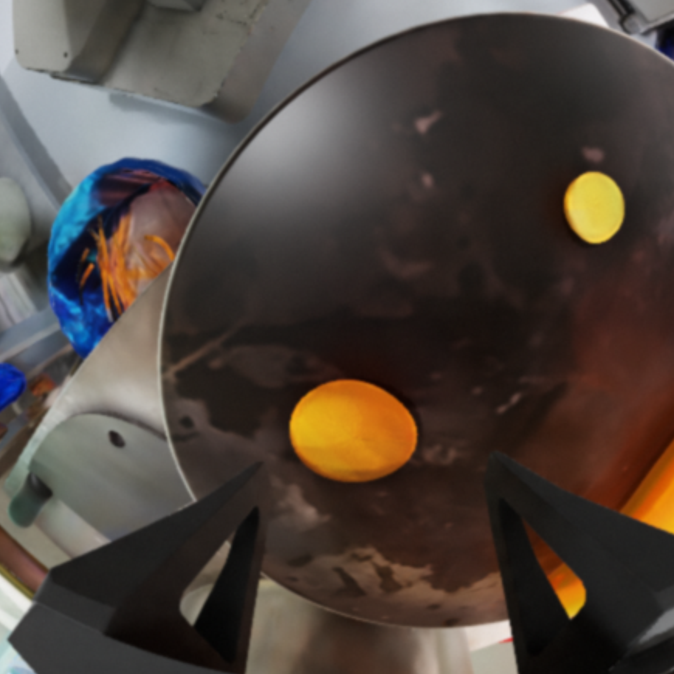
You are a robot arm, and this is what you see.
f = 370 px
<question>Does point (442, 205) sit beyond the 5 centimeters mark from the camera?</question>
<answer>yep</answer>
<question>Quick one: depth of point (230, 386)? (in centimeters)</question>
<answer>Depth: 13.5 centimeters.</answer>
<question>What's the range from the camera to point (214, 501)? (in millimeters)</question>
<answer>It's 79 millimeters away.</answer>
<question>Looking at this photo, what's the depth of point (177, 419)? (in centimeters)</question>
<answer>14.4 centimeters from the camera.</answer>
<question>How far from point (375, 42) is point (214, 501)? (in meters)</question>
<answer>I get 0.136 meters.</answer>
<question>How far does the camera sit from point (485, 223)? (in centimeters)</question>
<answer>I'd estimate 10.6 centimeters.</answer>
